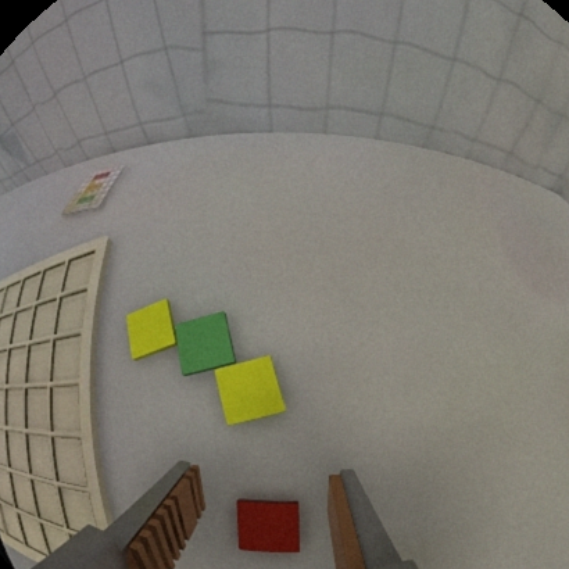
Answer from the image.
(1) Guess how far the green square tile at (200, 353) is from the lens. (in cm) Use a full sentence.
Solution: From the lens, the green square tile at (200, 353) is about 11.2 cm away.
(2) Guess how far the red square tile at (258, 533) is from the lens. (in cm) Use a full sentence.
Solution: From the lens, the red square tile at (258, 533) is about 7.4 cm away.
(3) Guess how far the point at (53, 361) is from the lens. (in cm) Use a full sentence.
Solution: From the lens, the point at (53, 361) is about 11.2 cm away.
